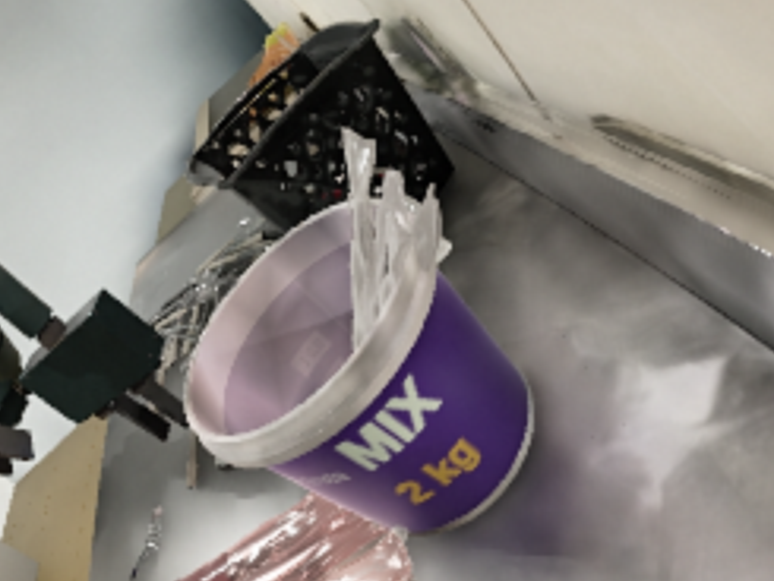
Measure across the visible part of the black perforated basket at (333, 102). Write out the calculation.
Real size ≈ 21.4 cm
Edge pixels: (230, 190), (410, 96)
Apparent size = sqrt((410 - 230)^2 + (190 - 96)^2) = 203 px
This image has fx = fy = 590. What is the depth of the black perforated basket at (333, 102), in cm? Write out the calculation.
Depth = focal length * real size / apparent size = 590 * 21.4 / 203 = 62.2 cm
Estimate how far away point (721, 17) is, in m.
0.186
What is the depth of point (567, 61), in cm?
34.5
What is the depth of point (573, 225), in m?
0.479
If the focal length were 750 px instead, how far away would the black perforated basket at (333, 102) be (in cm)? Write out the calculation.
Depth = focal length * real size / apparent size = 750 * 21.4 / 203 = 79.1 cm
